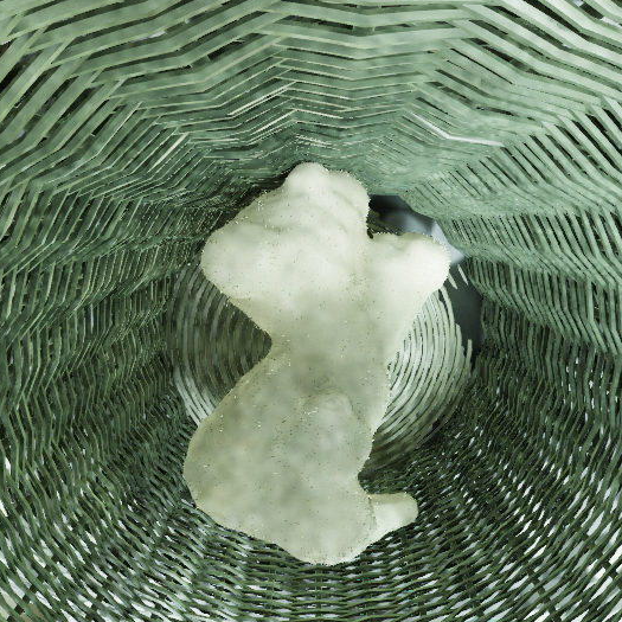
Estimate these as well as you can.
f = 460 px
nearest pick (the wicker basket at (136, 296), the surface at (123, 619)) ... The surface at (123, 619)
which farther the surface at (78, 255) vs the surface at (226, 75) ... The surface at (78, 255)
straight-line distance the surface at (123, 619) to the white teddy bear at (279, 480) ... 9 centimetres
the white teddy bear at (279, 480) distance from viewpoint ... 16 centimetres
